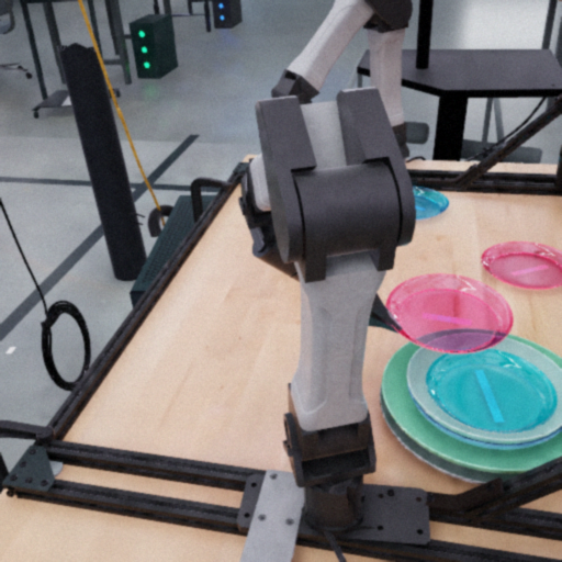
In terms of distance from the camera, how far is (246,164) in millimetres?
1511

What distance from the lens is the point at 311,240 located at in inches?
16.41

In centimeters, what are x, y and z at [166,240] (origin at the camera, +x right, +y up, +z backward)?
(-33.4, 11.7, -180.8)

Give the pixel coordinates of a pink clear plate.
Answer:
[480,319]

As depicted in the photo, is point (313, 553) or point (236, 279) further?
point (236, 279)

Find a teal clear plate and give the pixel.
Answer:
(485, 393)

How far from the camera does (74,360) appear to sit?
7.408 ft

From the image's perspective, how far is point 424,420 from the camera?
78.1 centimetres

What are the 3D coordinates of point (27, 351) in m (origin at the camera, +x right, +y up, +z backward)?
(-0.943, -0.264, -2.316)

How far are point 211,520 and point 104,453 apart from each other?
0.173 meters

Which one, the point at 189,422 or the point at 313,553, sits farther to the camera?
the point at 189,422

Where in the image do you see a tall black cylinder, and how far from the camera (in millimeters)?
(99, 155), 2393 millimeters

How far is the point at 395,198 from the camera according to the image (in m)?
0.419

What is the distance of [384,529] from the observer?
0.637m

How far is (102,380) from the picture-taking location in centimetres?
88.9

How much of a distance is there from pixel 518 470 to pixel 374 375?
0.248 metres

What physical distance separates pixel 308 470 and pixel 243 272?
1.830 feet

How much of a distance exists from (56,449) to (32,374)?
1572 millimetres

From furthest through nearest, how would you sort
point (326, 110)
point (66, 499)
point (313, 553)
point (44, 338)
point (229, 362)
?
point (44, 338) → point (229, 362) → point (66, 499) → point (313, 553) → point (326, 110)

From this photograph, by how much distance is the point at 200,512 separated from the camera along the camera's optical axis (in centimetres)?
67.8
